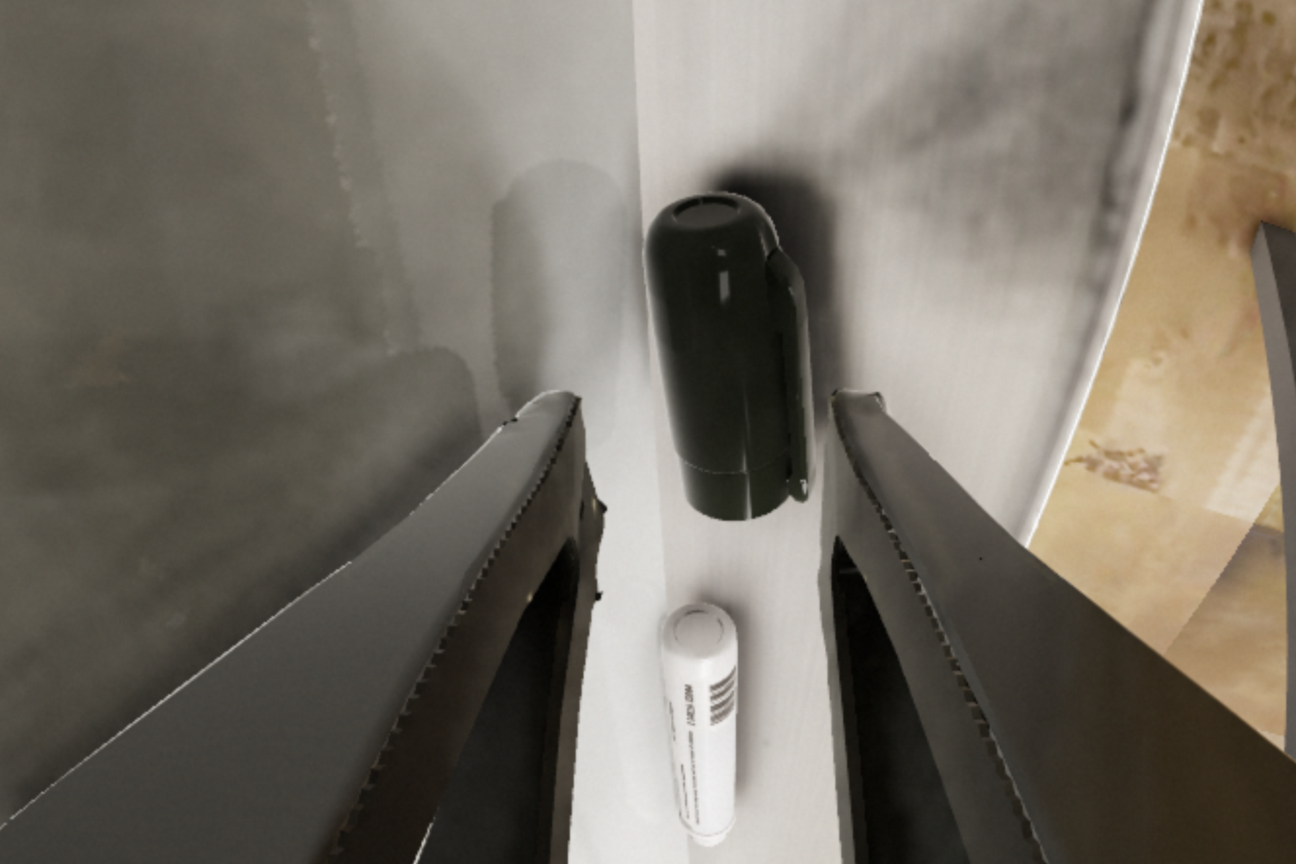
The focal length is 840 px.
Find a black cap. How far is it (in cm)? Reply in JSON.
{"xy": [730, 428], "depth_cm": 9.9}
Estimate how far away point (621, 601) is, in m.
0.128
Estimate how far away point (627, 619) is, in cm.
13.3
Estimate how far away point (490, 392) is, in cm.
8.0
